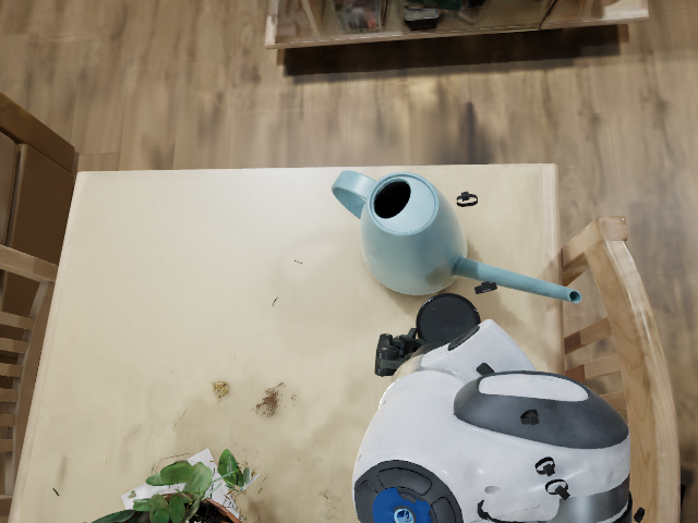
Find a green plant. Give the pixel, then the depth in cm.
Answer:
(199, 476), 70.3 cm

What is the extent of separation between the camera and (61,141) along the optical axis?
1.799m

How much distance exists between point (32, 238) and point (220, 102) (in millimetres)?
671

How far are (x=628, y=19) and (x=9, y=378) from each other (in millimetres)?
1872

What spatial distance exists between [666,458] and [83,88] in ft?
6.421

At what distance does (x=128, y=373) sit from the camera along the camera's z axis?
0.867 meters

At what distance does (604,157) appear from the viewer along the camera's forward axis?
1.585 metres

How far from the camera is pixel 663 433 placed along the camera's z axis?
0.623 m

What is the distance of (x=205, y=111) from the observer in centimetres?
184.8

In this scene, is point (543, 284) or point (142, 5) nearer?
point (543, 284)

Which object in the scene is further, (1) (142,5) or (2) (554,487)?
(1) (142,5)

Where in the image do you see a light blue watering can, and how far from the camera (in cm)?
[410, 220], 67.4 cm

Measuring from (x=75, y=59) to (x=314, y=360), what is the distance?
1670 mm

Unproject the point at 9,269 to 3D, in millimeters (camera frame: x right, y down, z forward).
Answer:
(-632, 15, 1110)

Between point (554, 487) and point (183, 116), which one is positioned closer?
point (554, 487)

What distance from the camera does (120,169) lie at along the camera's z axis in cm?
184.5

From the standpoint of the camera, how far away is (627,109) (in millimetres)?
1611

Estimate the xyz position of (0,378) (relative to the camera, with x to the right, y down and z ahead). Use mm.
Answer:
(-878, 296, 1504)

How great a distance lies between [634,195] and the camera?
154.4 centimetres
